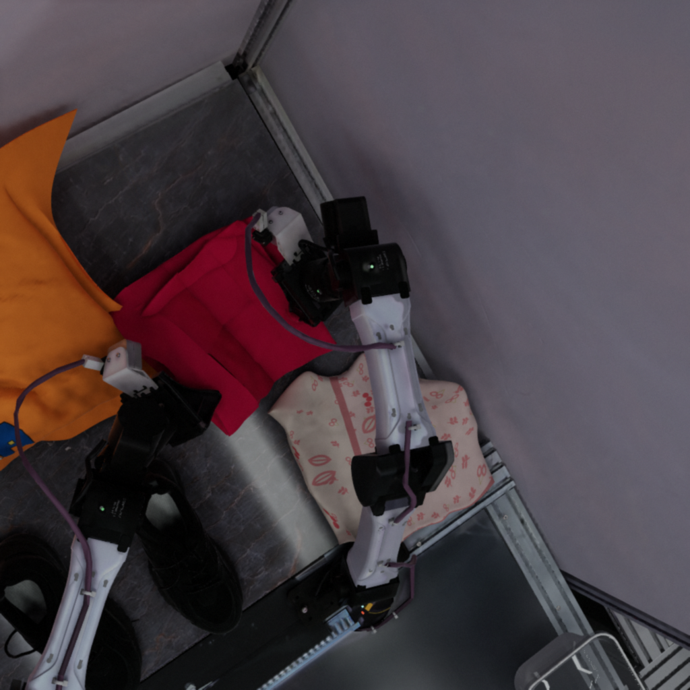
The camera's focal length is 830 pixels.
Between the black shoe @ (203, 583) and point (81, 497), the one lying at greater depth is the black shoe @ (203, 583).
The distance between the lens and point (474, 658) is 137.2 centimeters.
From the lens, point (69, 211) is about 119.2 centimeters away.
